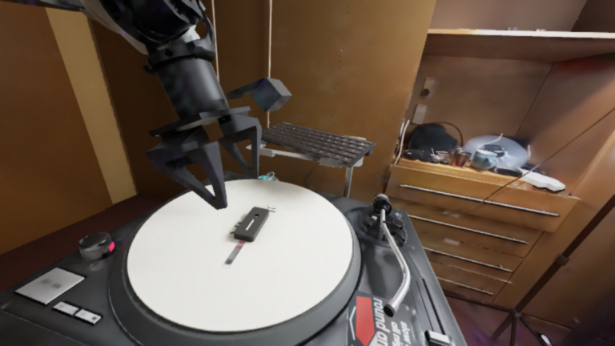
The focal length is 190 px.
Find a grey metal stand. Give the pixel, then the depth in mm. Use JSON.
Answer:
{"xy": [329, 162], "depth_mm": 348}

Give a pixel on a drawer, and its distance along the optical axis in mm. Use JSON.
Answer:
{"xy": [511, 242], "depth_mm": 1055}

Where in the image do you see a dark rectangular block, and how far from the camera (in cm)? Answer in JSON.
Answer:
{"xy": [247, 229], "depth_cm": 26.8}

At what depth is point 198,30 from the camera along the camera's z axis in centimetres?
115.8

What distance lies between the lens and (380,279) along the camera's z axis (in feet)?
0.821

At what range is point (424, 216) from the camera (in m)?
1.148

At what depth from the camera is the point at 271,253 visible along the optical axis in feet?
0.814

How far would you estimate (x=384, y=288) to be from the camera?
23.9cm

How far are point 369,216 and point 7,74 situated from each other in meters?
2.075

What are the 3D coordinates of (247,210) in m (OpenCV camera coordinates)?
(-0.102, 0.063, 0.325)

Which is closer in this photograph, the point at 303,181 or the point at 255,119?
the point at 255,119

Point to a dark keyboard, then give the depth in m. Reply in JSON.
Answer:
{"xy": [291, 140], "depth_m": 0.438}

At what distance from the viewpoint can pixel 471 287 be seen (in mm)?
1183

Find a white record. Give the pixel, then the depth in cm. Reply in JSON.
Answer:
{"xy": [194, 264], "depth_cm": 21.9}

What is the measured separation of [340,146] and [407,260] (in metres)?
0.231

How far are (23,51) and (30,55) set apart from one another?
0.028 meters

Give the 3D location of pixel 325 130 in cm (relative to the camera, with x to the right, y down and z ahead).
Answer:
(10.7, -25.3, 114.1)

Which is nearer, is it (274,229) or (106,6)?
(106,6)

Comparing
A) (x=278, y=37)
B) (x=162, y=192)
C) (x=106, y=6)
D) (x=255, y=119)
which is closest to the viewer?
(x=106, y=6)

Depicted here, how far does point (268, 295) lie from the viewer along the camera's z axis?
0.199 metres

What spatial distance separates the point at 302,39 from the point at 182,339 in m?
1.196

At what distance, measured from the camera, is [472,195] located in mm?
1017
